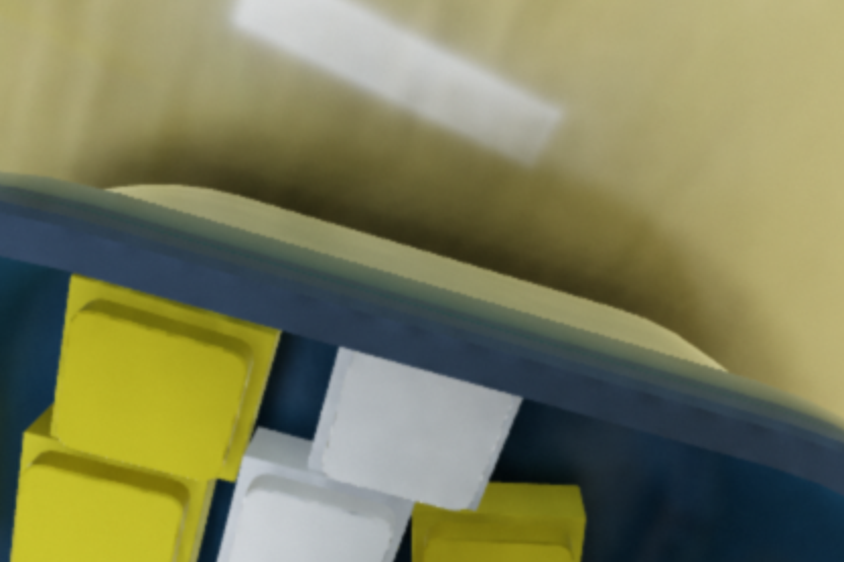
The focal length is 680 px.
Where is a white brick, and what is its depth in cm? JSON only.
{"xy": [323, 544], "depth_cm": 12.0}
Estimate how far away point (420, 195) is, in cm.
11.3
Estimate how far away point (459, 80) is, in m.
0.106
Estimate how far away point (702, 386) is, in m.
0.063
